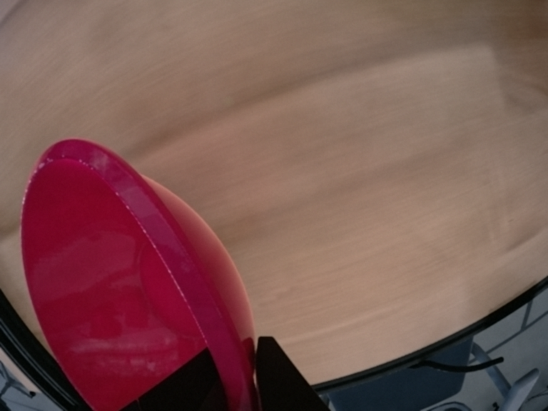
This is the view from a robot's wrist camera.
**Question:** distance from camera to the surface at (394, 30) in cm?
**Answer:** 10 cm

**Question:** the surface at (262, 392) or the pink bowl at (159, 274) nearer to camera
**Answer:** the surface at (262, 392)

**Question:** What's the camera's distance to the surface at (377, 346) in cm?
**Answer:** 17 cm

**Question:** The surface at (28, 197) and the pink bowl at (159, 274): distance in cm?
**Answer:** 6 cm

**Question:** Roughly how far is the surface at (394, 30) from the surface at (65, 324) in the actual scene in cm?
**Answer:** 21 cm

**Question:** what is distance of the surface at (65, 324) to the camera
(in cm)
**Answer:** 10 cm

